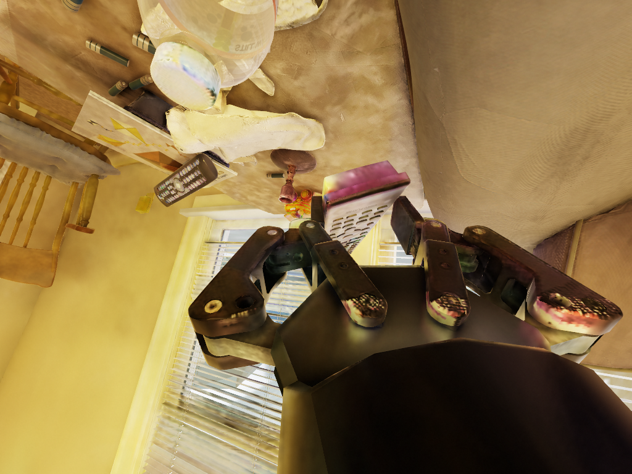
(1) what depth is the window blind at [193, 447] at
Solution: about 32 in
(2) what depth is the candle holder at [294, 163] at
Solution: about 20 in
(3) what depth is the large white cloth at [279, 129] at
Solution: about 15 in
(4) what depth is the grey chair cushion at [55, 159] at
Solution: about 41 in
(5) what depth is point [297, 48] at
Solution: about 12 in
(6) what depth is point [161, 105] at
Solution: about 16 in
